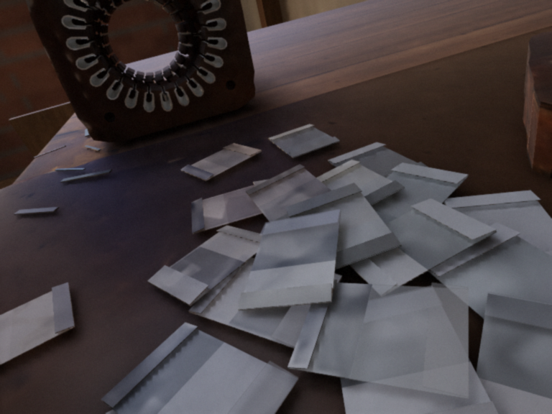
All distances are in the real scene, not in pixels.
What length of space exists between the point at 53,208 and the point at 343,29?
48.4 cm

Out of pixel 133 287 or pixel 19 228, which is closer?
pixel 133 287

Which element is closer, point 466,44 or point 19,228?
point 19,228

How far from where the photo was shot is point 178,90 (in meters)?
0.299

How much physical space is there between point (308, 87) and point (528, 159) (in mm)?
198

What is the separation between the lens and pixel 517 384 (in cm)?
7.0

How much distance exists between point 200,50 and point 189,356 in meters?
0.238

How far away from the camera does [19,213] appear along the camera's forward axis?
7.60 inches

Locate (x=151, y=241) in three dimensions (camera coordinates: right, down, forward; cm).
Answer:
(-4.8, 1.3, 14.9)

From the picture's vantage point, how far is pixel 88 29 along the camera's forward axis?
9.34 inches

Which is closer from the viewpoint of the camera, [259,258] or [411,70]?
[259,258]

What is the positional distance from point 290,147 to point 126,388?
0.136m

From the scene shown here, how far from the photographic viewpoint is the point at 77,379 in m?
0.098

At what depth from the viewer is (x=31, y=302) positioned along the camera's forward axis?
126 mm

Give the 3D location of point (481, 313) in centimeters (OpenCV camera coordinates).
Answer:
(4.6, 2.4, 8.6)

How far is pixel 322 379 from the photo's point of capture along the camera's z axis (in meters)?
0.083

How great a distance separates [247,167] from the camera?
0.626ft
